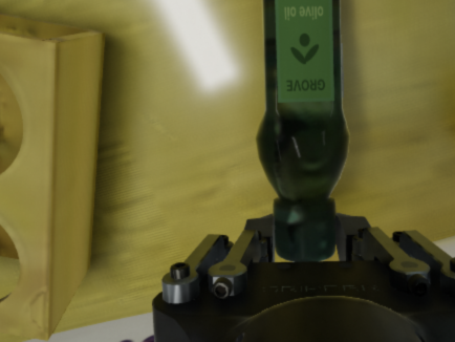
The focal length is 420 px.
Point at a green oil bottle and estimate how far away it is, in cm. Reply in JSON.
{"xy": [301, 145], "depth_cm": 19.0}
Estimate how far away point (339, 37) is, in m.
0.195
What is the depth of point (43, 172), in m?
0.200
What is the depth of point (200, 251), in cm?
13.6
